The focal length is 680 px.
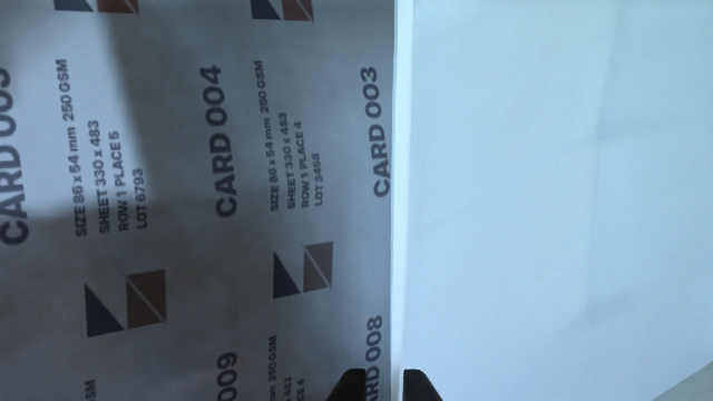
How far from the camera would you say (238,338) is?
0.704 ft

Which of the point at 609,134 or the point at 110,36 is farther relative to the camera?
the point at 609,134

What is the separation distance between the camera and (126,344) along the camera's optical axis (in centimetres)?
19.4

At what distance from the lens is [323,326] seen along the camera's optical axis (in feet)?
0.76

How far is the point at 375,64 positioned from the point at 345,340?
0.317ft

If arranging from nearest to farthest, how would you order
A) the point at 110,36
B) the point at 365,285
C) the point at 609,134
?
the point at 110,36, the point at 365,285, the point at 609,134

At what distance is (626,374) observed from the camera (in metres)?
0.35

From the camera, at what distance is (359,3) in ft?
0.76

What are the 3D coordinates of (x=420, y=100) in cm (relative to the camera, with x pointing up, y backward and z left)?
(2.8, -19.0, -1.8)

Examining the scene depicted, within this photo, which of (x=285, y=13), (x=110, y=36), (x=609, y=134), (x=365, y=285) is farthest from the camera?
(x=609, y=134)

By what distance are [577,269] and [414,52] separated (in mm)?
156

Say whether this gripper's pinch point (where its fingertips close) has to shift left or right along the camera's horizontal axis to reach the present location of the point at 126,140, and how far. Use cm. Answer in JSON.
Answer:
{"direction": "left", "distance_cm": 6.7}

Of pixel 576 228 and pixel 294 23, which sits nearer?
pixel 294 23

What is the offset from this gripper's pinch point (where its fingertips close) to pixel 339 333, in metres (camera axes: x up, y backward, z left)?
(-0.013, -0.124, 0.011)

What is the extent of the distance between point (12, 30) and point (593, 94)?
0.666ft

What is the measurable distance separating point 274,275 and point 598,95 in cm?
14.9

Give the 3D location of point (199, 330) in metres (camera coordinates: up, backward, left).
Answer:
(-0.039, -0.206, 0.047)

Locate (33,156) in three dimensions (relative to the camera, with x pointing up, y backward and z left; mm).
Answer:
(11, -173, 82)

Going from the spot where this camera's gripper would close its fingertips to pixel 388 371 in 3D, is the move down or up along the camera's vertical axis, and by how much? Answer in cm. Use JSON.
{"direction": "down", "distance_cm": 3.1}

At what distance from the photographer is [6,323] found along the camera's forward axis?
0.17m

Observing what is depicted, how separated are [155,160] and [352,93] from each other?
71mm

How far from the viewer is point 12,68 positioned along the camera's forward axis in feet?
0.56

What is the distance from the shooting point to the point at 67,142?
178 millimetres

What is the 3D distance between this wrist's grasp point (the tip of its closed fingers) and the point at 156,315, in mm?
104

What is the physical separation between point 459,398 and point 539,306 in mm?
54

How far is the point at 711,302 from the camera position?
0.37 metres

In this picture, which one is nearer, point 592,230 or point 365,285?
point 365,285
